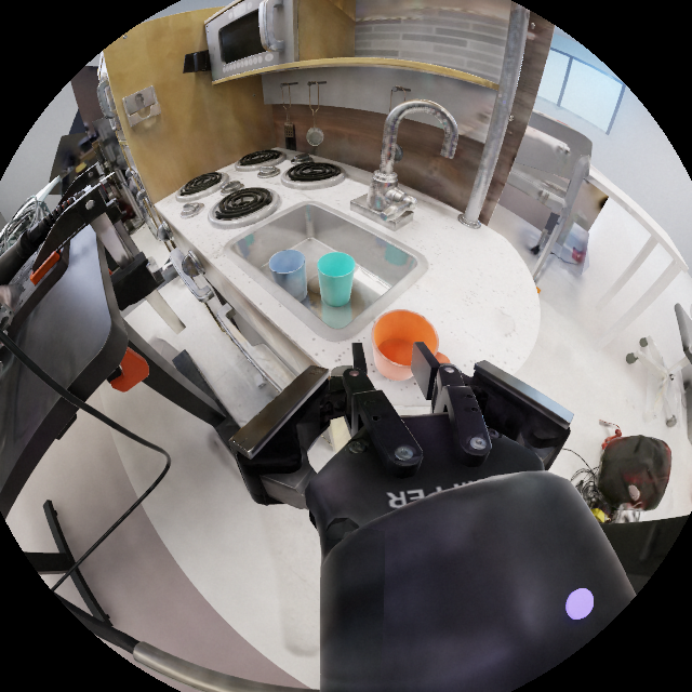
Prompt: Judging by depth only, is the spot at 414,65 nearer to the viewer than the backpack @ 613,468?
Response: Yes

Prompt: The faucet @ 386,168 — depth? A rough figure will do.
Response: 0.31 m

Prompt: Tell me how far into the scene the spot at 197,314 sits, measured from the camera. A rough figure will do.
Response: 0.98 m

